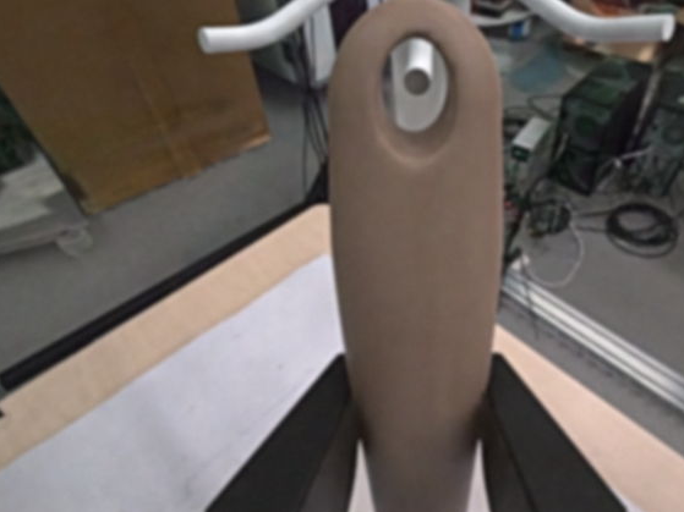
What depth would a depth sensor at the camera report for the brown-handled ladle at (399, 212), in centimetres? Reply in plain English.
5.2 centimeters from the camera.
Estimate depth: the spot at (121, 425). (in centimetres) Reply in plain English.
Approximately 50.1 centimeters.
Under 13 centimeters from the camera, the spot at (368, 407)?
Yes.
